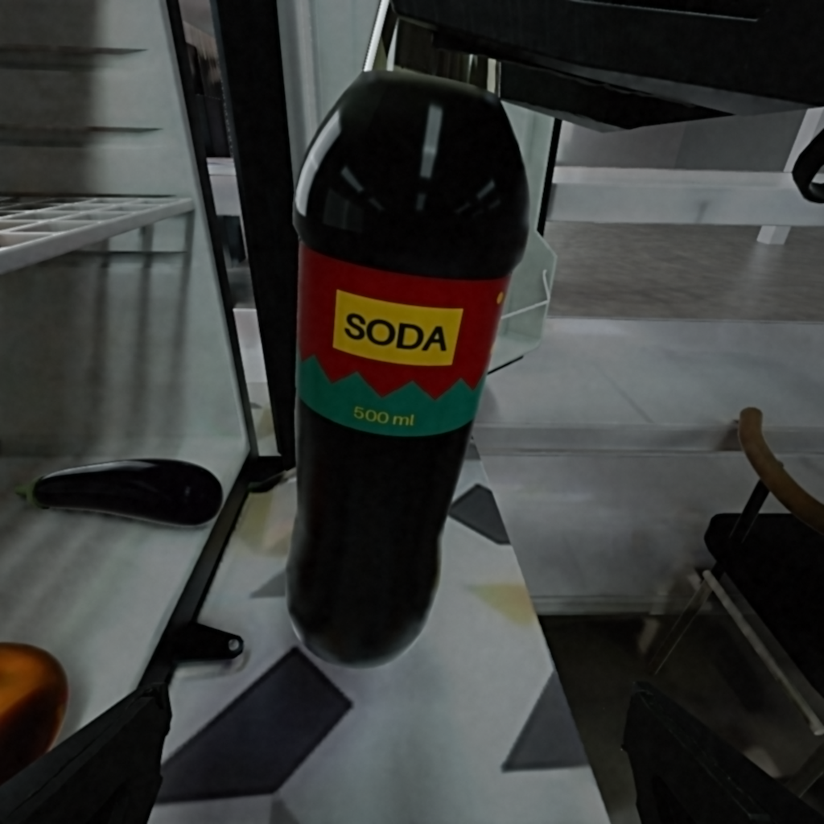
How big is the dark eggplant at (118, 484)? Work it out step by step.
True size ≈ 14.5 cm
Edge pixels: (40, 475), (223, 498)
Apparent size = √((223 − 40)² + (498 − 475)²) = 184 px
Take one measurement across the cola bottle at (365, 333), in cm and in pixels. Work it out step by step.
True size ≈ 5.5 cm
Edge pixels: (297, 316), (489, 365)
Apparent size = √((489 − 297)² + (365 − 316)²) = 198 px
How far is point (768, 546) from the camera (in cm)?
82.8
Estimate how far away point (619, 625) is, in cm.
120.2
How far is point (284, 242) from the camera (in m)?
0.363
